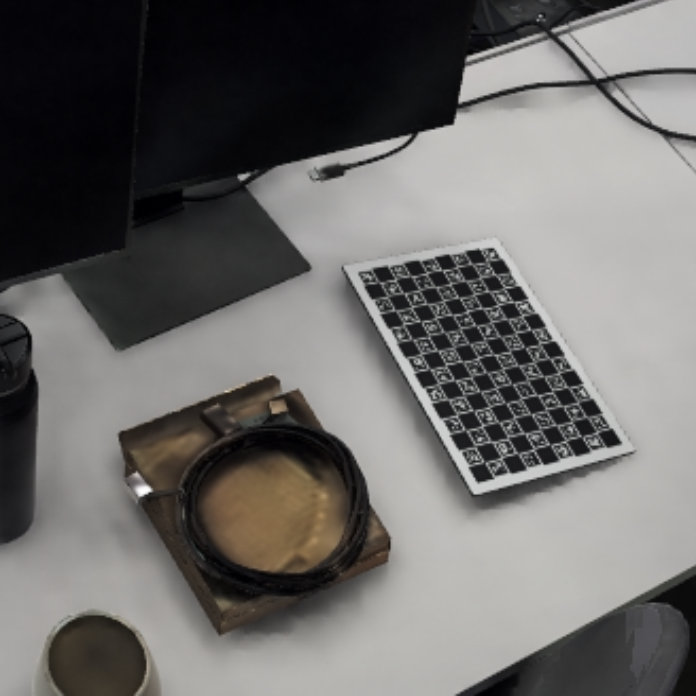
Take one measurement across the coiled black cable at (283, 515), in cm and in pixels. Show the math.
Actual span: about 17.3 cm
Edge pixels: (212, 444), (342, 574)
Apparent span = sqrt((342 - 212)^2 + (574 - 444)^2) = 184 px
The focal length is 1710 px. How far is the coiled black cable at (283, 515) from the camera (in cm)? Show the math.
Depth = focal length * actual span / apparent span = 1710 * 17.3 / 184 = 160.8 cm
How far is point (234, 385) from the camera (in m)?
1.69
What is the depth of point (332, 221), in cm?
185.7
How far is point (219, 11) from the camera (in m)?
1.53
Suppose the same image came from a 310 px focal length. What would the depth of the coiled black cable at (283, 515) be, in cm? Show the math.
Depth = focal length * actual span / apparent span = 310 * 17.3 / 184 = 29.1 cm
